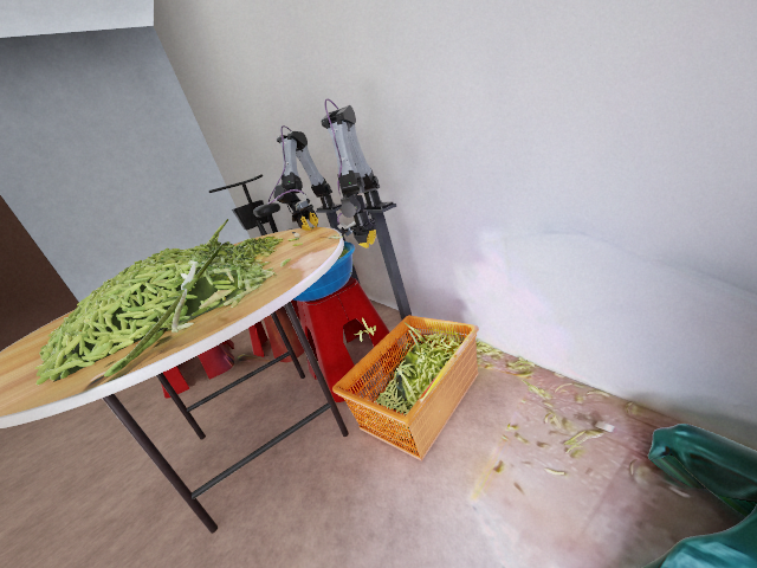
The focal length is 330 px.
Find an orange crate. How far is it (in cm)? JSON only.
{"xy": [425, 427], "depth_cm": 111.8}
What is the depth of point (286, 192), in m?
1.373
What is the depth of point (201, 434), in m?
1.540
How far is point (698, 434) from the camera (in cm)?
82.9
